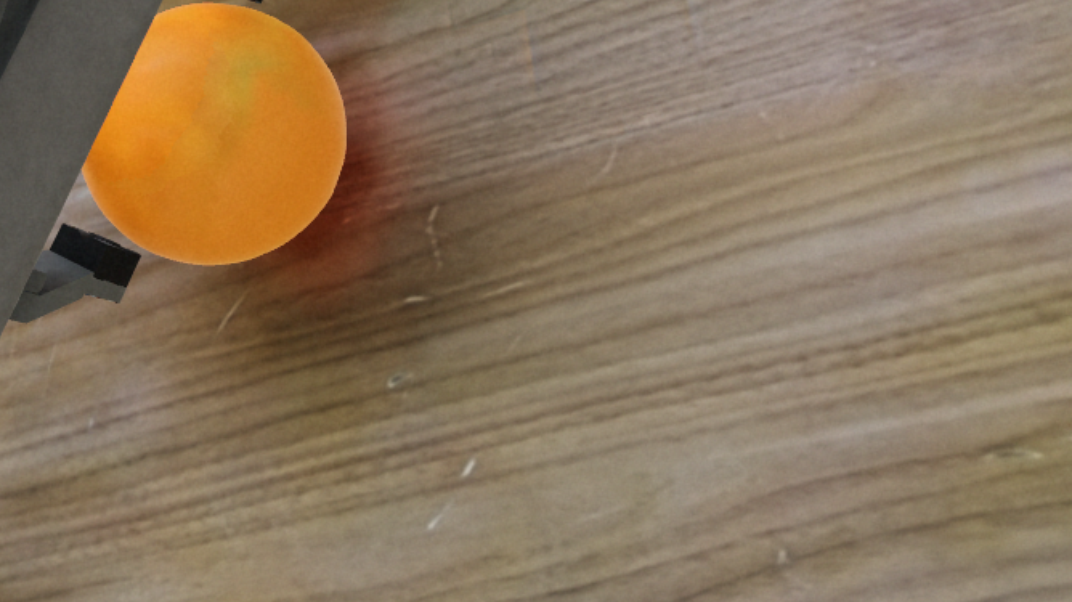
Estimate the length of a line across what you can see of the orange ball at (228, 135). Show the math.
Actual size: about 7.4 cm
Opposite edges: (169, 258), (283, 22)
Apparent size = sqrt((283 - 169)^2 + (258 - 22)^2) = 262 px
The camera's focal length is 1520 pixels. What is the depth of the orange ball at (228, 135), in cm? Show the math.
Distance = focal length * actual size / apparent size = 1520 * 7.4 / 262 = 42.9 cm
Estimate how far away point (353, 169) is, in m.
0.474
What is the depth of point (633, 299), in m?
0.428
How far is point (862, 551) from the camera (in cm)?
38.7
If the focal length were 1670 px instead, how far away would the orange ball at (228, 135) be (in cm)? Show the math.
Distance = focal length * actual size / apparent size = 1670 * 7.4 / 262 = 47.2 cm
